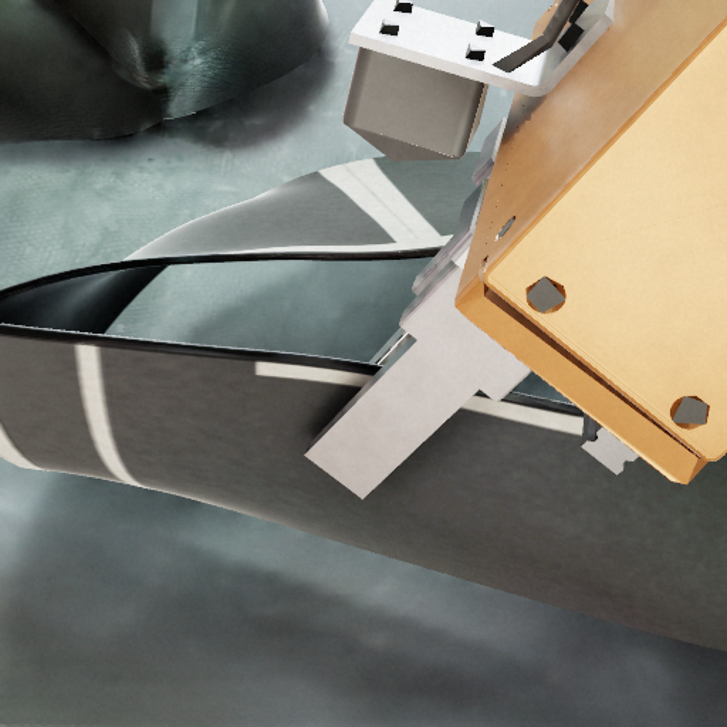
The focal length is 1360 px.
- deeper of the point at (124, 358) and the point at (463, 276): the point at (124, 358)
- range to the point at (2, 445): 32.2 centimeters
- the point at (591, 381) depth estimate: 19.1 centimeters
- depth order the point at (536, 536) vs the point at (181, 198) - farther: the point at (181, 198)
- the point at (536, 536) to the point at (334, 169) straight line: 15.0 centimeters
